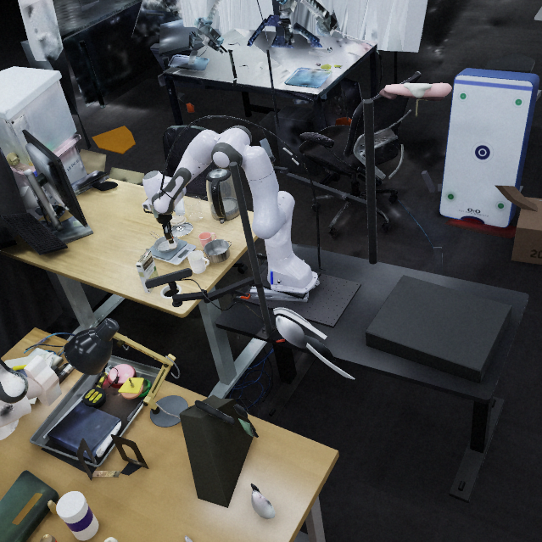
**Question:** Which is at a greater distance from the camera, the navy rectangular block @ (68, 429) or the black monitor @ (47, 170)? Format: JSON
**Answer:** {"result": "black monitor"}

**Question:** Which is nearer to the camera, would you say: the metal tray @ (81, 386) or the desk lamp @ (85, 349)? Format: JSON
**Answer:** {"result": "desk lamp"}

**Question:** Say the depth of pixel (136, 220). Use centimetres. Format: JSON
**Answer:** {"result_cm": 319}

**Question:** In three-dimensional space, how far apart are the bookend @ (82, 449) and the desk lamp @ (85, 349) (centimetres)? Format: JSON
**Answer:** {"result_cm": 37}

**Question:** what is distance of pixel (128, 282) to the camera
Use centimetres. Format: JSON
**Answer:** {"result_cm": 280}

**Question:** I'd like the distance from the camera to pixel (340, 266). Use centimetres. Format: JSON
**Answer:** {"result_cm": 279}

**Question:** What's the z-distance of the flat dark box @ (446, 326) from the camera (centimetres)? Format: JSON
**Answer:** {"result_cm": 231}

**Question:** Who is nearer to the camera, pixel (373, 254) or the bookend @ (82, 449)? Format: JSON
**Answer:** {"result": "bookend @ (82, 449)"}

